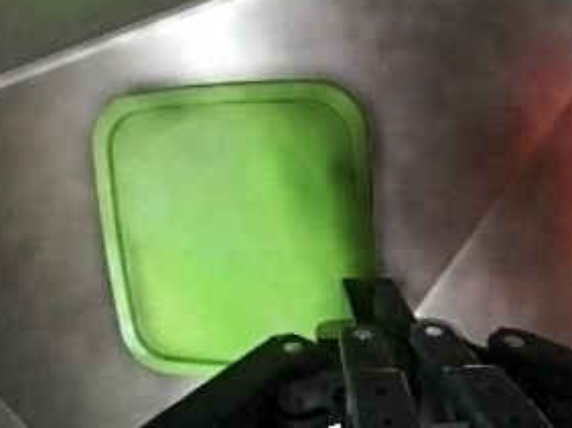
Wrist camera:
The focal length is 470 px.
Question: How much distance separates the camera from the green lid at [254, 211]?
Answer: 167mm

Question: Tell me the distance from the viewpoint to pixel [341, 7].
Answer: 146mm

Question: From where this photo was taken, how far away is pixel [353, 374]?
Answer: 100mm

